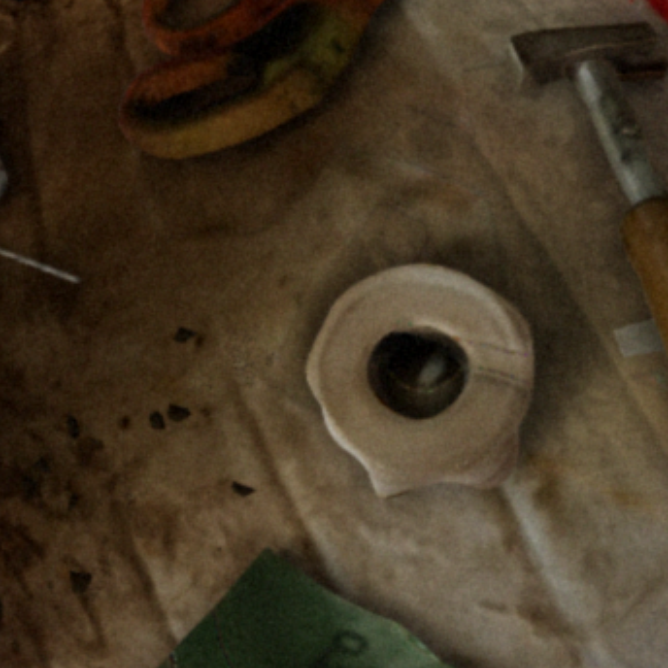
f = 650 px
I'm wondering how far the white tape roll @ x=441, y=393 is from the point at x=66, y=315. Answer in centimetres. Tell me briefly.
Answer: 12.5 cm
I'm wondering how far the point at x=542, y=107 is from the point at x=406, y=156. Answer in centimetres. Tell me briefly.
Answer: 5.0 cm
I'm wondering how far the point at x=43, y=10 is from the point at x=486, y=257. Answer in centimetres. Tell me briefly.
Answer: 22.6 cm
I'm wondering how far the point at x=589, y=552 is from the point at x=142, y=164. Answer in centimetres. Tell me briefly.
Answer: 19.1 cm
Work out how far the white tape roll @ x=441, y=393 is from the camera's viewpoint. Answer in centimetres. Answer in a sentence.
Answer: I'd estimate 18.1 cm.
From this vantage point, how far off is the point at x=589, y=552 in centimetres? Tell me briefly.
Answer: Roughly 16.6 cm.
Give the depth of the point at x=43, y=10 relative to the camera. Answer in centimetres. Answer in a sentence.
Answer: Its depth is about 25.1 cm.
